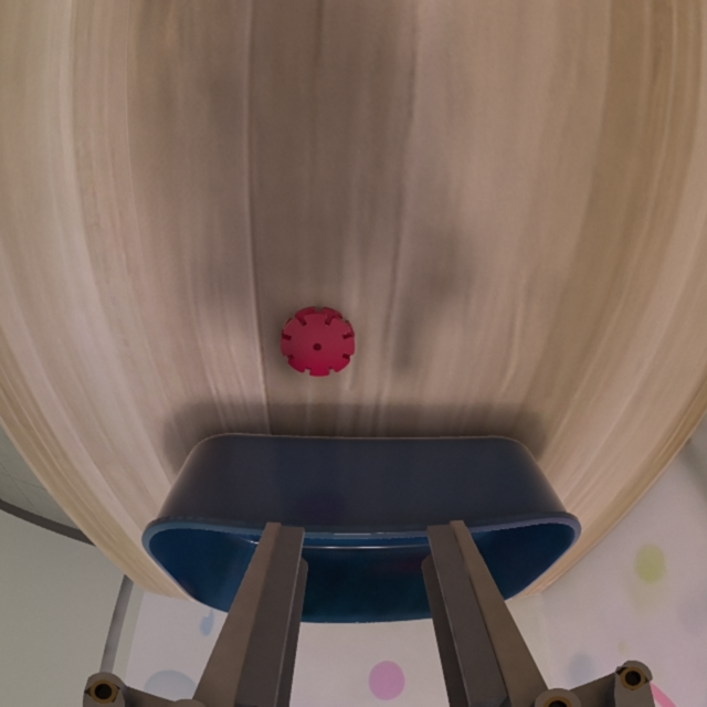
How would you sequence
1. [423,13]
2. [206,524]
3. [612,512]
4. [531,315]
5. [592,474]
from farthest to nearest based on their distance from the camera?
[612,512] > [592,474] > [531,315] > [206,524] > [423,13]

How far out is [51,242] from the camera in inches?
4.93

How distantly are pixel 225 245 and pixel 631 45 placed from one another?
19.5 cm

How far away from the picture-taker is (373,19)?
0.088 m

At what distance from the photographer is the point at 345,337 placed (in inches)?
6.14

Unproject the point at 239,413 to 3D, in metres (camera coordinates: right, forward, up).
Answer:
(-0.061, 0.186, -0.032)

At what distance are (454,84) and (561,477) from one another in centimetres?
26.3

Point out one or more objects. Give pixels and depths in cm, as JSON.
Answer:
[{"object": "red notched disc", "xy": [329, 337], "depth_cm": 15.4}]

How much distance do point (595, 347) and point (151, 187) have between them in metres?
0.225

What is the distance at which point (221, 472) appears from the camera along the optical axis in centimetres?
16.0

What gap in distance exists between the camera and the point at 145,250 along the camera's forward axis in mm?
133

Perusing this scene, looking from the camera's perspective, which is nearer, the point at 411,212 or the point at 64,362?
the point at 411,212

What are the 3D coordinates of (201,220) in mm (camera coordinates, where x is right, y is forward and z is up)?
(-59, 128, 52)

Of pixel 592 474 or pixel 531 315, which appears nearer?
pixel 531 315

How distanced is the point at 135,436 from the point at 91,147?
0.167 metres

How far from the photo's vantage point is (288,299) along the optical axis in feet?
0.492

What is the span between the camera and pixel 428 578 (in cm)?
10.0

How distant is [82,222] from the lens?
123mm
